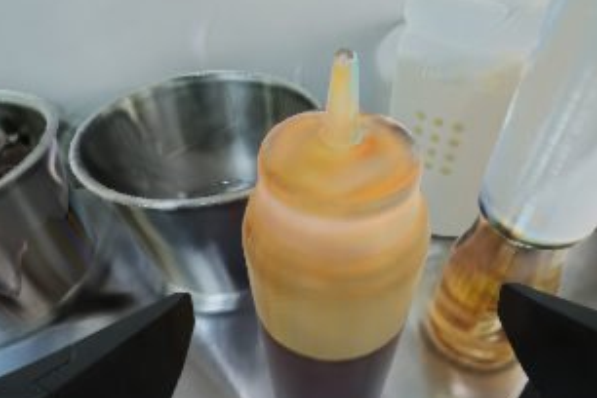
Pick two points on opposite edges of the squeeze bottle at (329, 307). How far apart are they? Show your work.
Real span ~ 5.8 cm
Opposite edges: (255, 304), (409, 312)
Apparent span = sqrt((409 - 255)**2 + (312 - 304)**2) = 154 px
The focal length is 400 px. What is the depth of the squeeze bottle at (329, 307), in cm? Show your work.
Depth = focal length * real span / apparent span = 400 * 5.8 / 154 = 15.1 cm
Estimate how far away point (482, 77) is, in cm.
22.0
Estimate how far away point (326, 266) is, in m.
0.119
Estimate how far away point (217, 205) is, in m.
0.206
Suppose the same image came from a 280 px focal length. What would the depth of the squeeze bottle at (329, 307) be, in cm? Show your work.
Depth = focal length * real span / apparent span = 280 * 5.8 / 154 = 10.5 cm
